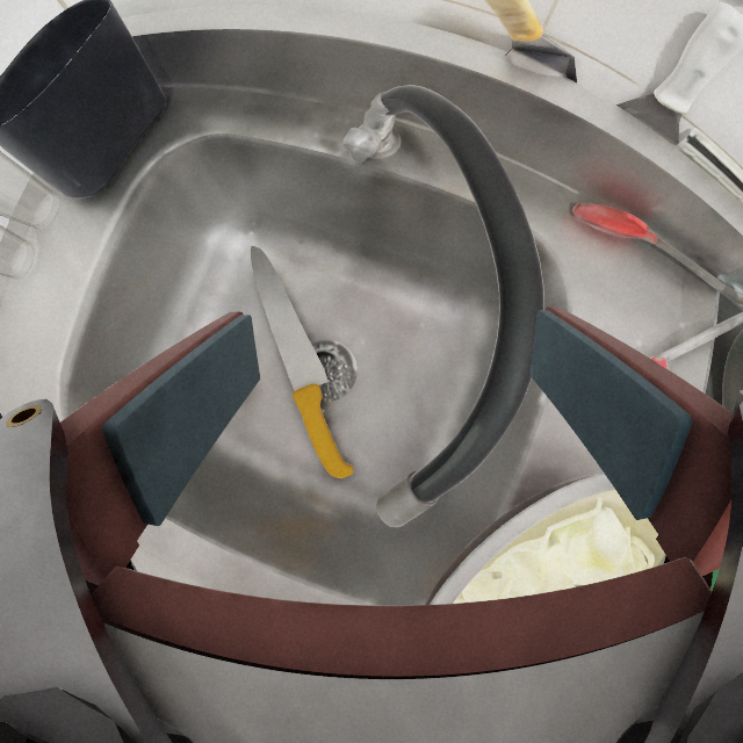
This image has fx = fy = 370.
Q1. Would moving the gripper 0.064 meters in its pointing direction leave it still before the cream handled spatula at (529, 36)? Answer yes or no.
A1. yes

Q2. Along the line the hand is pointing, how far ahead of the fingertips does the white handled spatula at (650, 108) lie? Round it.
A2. 19 centimeters along the approach axis.

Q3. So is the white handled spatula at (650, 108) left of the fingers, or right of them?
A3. From what I can see, right.

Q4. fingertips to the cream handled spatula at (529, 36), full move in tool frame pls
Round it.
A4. The hand-frame displacement from the fingertips to the cream handled spatula at (529, 36) is 10 centimeters to the right, 19 centimeters up and 16 centimeters forward.

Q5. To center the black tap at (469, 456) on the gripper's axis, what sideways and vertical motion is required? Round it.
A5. It's 4 centimeters to the right and 9 centimeters down.

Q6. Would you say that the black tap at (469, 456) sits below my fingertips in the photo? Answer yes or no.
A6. Yes.

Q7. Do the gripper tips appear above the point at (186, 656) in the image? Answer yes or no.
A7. Yes.

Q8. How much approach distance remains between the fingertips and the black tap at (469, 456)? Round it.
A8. Estimated 6 centimeters.

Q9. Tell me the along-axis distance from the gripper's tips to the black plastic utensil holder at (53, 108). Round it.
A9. 16 centimeters along the approach axis.

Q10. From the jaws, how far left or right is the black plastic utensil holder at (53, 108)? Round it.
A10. From here, 32 centimeters to the left.

